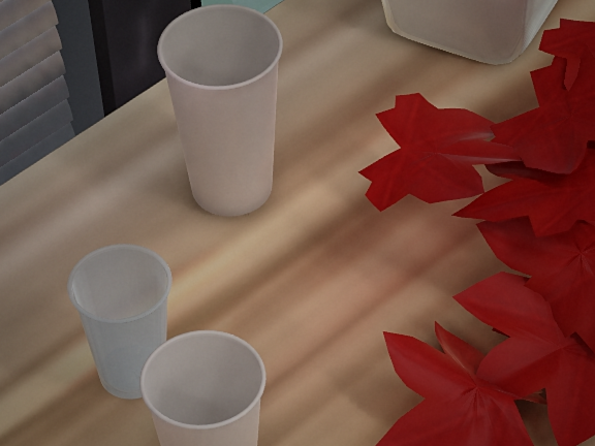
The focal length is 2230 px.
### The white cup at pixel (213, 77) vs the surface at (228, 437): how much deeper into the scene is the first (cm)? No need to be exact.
Approximately 19cm

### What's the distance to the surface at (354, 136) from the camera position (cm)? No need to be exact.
Approximately 147cm

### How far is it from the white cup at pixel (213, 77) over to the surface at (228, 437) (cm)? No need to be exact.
Approximately 29cm

